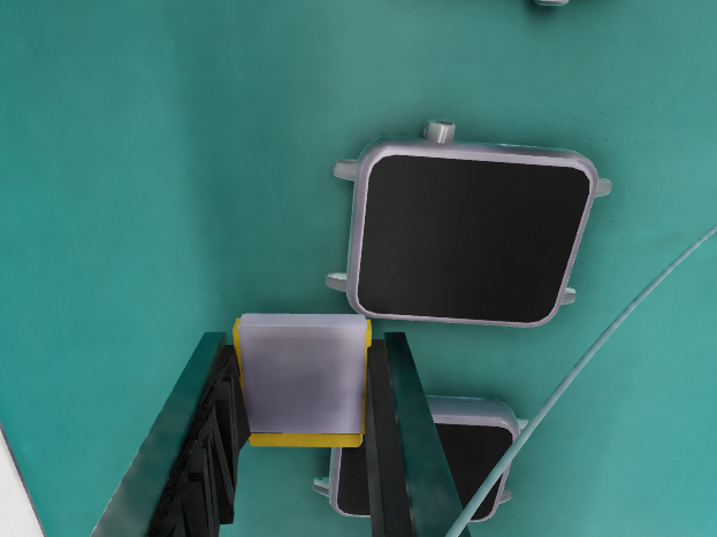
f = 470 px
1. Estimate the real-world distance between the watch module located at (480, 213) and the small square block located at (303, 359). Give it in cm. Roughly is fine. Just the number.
5
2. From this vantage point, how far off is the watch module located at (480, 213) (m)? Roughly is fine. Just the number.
0.10
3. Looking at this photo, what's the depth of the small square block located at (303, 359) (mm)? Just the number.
81
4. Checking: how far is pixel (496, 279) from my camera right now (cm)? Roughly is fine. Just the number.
10
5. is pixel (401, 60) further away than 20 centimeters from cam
No.
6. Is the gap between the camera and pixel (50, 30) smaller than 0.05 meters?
No.
